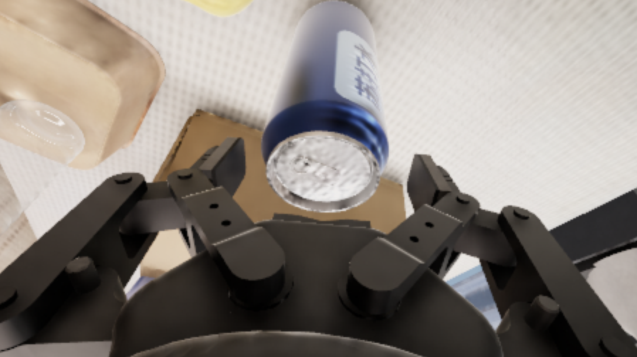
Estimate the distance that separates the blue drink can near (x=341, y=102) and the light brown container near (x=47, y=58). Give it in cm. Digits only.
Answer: 23.7
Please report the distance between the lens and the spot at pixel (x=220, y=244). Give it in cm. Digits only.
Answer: 6.8
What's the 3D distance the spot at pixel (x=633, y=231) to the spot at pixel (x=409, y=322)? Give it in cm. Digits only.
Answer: 59.4
